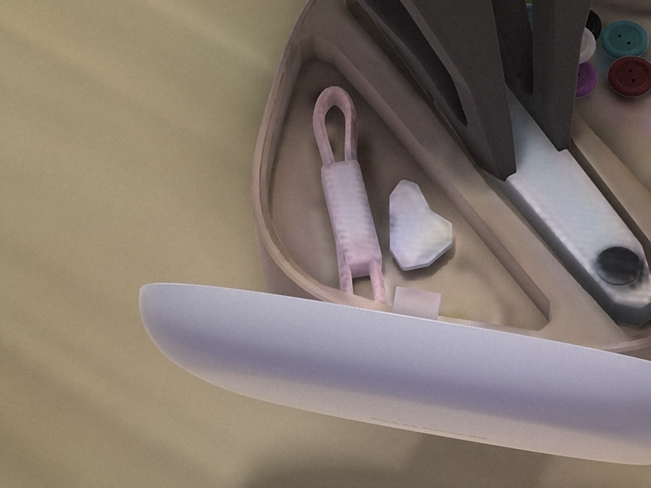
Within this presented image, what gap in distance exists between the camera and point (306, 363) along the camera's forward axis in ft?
1.480

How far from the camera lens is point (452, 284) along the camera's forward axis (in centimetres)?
57.0

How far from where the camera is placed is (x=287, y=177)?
589 millimetres

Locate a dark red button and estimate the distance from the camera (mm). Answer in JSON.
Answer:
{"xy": [629, 71], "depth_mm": 601}

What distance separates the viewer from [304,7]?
60.6 cm

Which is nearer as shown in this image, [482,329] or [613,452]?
[482,329]

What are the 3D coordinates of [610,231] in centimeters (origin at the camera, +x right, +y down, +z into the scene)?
(6.4, -0.3, 56.6)

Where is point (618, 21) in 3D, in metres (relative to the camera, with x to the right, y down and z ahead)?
(0.070, -0.053, 0.607)

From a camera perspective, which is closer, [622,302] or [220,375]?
[220,375]

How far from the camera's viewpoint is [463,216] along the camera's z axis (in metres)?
0.581

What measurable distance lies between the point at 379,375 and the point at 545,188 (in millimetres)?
137

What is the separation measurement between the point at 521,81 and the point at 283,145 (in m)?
0.058

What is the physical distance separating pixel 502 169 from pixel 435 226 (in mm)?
20

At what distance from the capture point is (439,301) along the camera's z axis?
17.53 inches

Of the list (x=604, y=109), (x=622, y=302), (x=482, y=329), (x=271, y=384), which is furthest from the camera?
(x=604, y=109)

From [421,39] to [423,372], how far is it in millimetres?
148

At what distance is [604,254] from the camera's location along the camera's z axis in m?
0.562

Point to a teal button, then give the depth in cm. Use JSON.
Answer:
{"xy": [631, 33], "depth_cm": 60.6}

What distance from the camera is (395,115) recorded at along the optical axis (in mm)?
588
